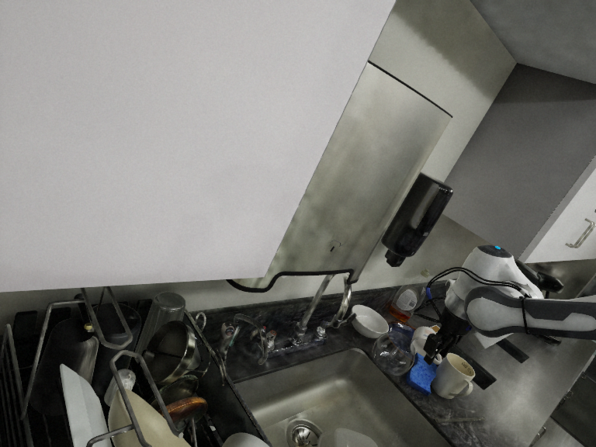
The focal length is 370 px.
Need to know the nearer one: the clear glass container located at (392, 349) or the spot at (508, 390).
the clear glass container located at (392, 349)
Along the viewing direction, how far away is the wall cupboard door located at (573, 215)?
1.105 m
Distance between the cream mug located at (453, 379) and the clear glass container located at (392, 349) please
0.204 m
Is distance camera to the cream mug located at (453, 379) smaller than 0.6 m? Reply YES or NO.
NO
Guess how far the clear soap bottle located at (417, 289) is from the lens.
1.393 m
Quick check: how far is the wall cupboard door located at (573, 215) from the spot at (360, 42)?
1.131 m
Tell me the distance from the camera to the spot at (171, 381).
0.561 m
